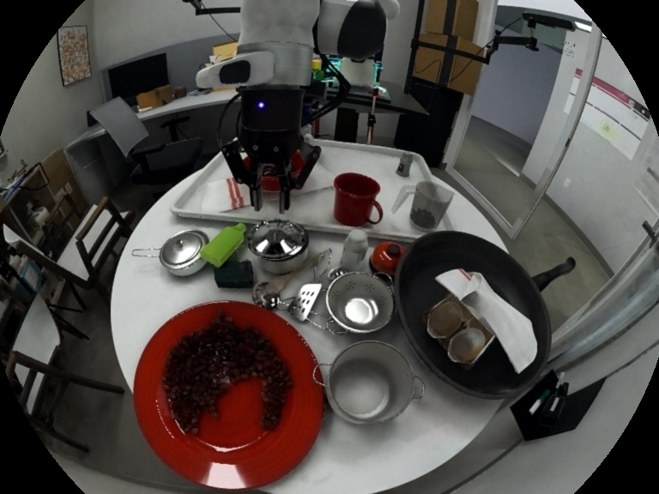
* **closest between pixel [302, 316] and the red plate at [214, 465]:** The red plate at [214, 465]
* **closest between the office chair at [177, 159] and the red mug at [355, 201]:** The red mug
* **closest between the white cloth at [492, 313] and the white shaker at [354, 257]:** The white cloth
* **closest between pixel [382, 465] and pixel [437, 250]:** Pixel [382, 465]
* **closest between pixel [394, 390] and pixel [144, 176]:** Pixel [394, 390]
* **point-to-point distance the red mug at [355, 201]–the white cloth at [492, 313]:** 30 centimetres
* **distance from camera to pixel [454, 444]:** 21 centimetres
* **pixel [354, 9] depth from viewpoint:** 19 centimetres
